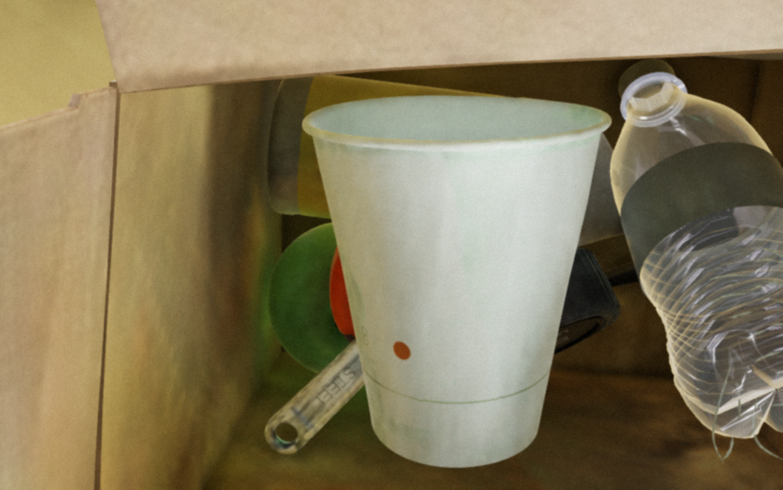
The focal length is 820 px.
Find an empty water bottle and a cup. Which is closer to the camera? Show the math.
Empty water bottle: pixel (667, 164), depth ≈ 31.2 cm
Cup: pixel (469, 269), depth ≈ 23.2 cm
Compare the depths: 23.2 < 31.2
Answer: cup
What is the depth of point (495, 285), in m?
0.235
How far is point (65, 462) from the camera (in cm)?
19.3
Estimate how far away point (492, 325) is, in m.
0.241
